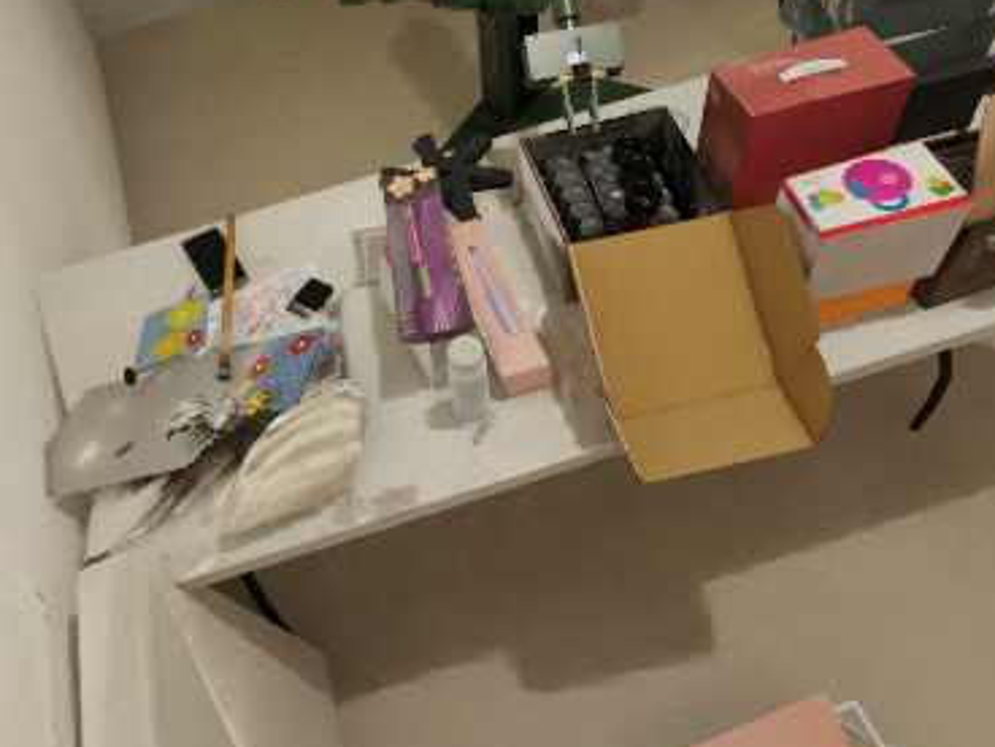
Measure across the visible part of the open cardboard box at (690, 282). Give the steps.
Real size ≈ 30.2 cm
Edges: (587, 324), (791, 242)
Size in pixels = √((791 - 587)² + (324 - 242)²) = 220 px
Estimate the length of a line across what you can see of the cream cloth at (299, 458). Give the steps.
Real size ≈ 23.2 cm
Edges: (227, 502), (367, 418)
Size in pixels = √((367 - 227)² + (502 - 418)²) = 163 px
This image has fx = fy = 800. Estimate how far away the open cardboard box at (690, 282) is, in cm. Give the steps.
Depth = focal length × real size / size in pixels = 800 × 30.2 / 220 = 109.8 cm
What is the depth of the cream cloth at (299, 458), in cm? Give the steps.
Depth = focal length × real size / size in pixels = 800 × 23.2 / 163 = 113.9 cm
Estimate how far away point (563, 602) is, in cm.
175.8
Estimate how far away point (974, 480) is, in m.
1.801
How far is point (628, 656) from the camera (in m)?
1.678
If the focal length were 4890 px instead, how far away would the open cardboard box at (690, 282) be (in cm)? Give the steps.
Depth = focal length × real size / size in pixels = 4890 × 30.2 / 220 = 671.3 cm
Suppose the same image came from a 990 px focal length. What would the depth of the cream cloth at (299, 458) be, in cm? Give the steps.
Depth = focal length × real size / size in pixels = 990 × 23.2 / 163 = 140.9 cm
